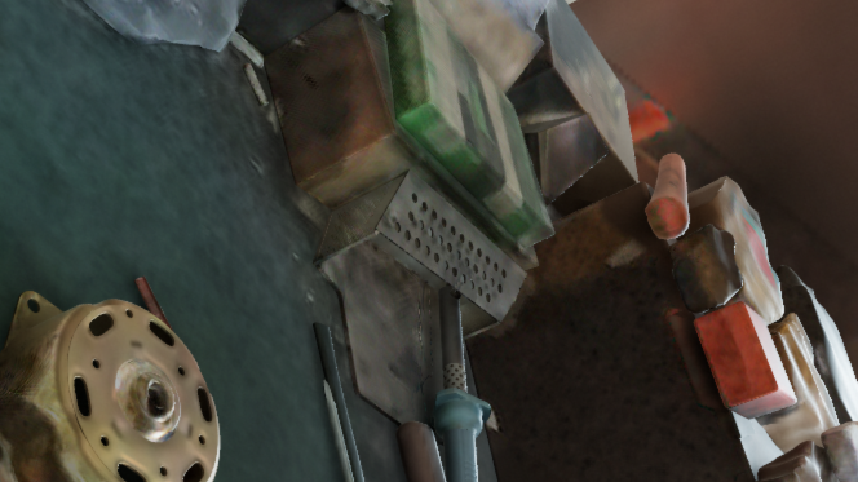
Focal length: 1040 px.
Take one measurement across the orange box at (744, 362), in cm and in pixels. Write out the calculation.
Actual span ≈ 7.1 cm
Opposite edges: (722, 307), (765, 414)
Span in pixels = √((765 − 722)² + (414 − 307)²) = 115 px
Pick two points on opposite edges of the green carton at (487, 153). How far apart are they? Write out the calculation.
Actual span ≈ 17.3 cm
Opposite edges: (383, 24), (553, 235)
Span in pixels = √((553 − 383)² + (235 − 24)²) = 271 px
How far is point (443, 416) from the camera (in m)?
0.59
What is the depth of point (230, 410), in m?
0.46
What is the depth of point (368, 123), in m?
0.58
